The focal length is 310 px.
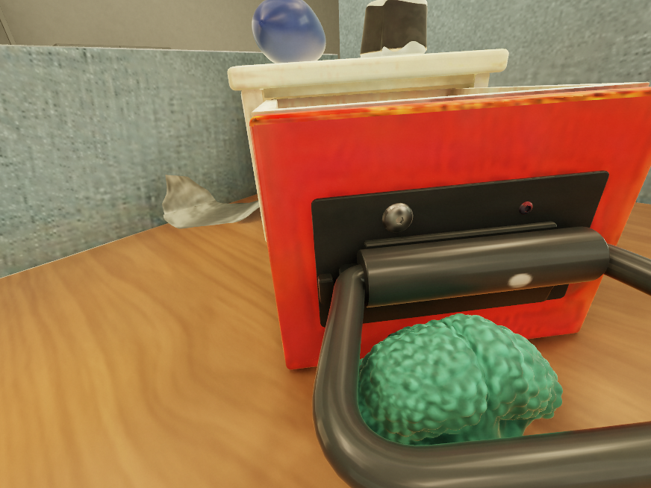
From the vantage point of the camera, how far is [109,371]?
0.12m

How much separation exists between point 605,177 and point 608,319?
73 millimetres

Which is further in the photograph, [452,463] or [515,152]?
[515,152]

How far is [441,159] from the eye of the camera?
0.281 feet

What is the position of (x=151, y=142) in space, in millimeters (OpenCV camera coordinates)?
(-141, -82, 248)

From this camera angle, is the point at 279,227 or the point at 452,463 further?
the point at 279,227

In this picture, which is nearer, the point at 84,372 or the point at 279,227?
the point at 279,227

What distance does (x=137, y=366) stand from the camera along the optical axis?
120 millimetres

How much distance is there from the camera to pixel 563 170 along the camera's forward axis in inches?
3.62

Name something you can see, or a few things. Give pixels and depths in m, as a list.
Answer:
- purple blue egg (291, 27): 0.197 m
- red-fronted drawer (553, 186): 0.092 m

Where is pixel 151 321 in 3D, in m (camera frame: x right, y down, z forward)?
(-0.082, 0.037, 0.144)

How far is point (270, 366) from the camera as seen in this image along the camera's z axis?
0.12 m

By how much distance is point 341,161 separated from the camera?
8.2cm

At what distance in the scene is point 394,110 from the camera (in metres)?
0.08

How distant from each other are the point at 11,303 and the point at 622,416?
0.27 meters

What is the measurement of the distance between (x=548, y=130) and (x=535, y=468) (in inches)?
3.19

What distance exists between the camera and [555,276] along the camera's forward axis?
8.8 cm

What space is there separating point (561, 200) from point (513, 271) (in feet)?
0.10
